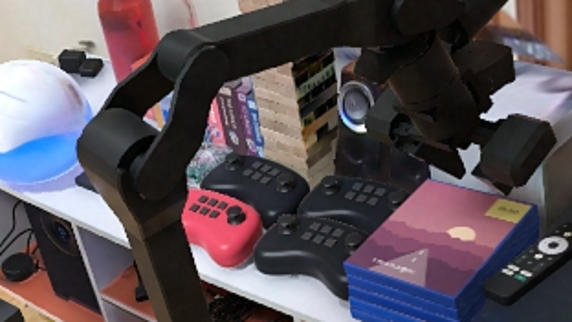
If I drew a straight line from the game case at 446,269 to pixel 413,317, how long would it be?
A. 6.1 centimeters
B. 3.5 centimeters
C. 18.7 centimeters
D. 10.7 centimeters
A
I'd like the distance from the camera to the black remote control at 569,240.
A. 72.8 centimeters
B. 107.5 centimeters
B
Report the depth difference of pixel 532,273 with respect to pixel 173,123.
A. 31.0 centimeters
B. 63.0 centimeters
A
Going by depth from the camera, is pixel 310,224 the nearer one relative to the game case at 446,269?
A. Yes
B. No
B
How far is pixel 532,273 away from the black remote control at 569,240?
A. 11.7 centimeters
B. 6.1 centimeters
B
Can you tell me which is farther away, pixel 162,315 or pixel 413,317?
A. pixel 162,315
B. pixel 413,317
B
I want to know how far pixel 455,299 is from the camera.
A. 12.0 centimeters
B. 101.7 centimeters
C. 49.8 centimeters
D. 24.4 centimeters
B
